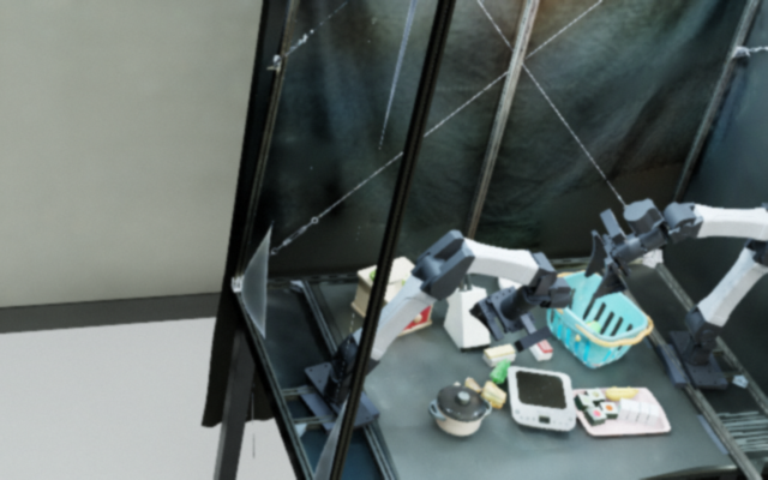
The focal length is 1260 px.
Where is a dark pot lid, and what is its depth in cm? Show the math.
Location: (460, 401)
Opposite edges: (439, 392), (484, 415)
Apparent size = sqrt((484 - 439)**2 + (415 - 392)**2) = 51 px
Real size ~ 11.3 cm
Distance from the camera = focal length * real size / apparent size = 1260 * 11.3 / 51 = 279.2 cm
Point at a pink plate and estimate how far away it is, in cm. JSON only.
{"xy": [611, 429], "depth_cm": 292.2}
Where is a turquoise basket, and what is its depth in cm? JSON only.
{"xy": [591, 349], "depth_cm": 303.6}
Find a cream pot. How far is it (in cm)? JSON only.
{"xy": [455, 430], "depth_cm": 279.1}
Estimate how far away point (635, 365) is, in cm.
313.2
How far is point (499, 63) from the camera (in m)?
2.938
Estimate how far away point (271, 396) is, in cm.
280.2
